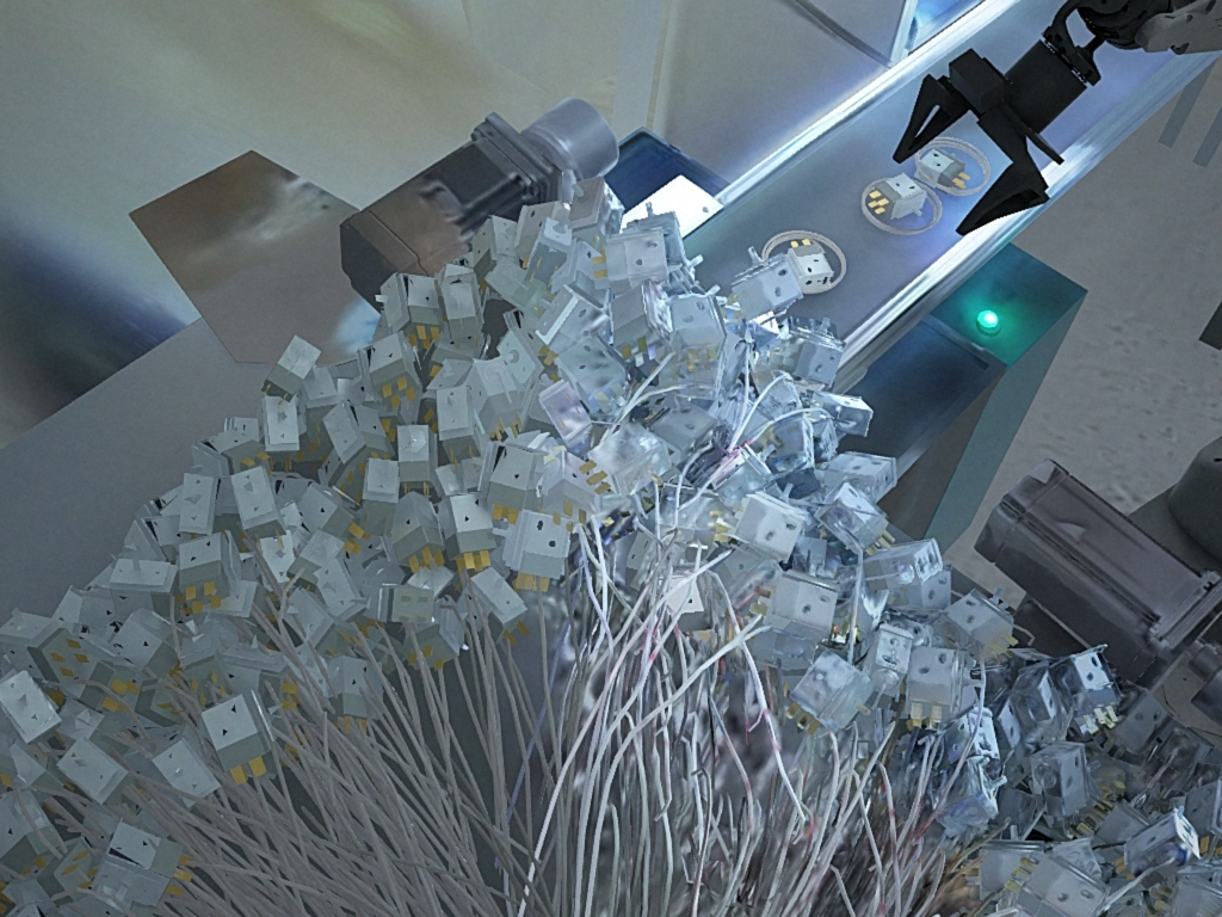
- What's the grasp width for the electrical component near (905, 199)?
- 0.08m
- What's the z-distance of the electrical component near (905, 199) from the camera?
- 1.51m
